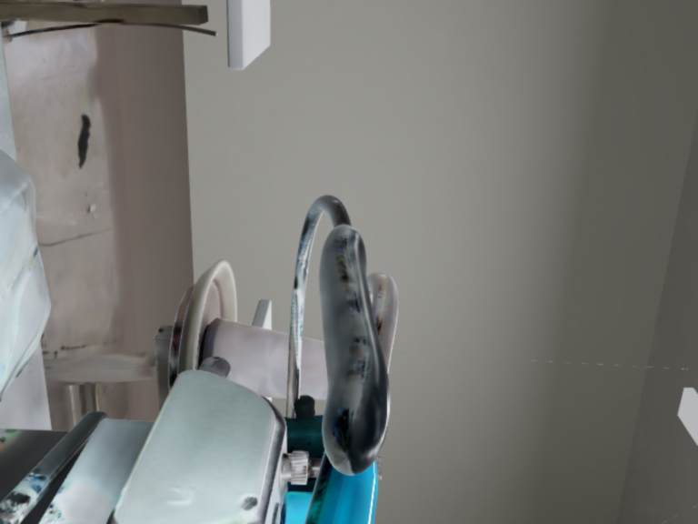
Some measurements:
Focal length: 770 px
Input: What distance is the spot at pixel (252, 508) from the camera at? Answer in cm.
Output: 26.9 cm
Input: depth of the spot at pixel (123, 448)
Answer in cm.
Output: 32.4 cm
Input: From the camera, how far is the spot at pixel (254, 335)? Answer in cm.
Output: 52.3 cm
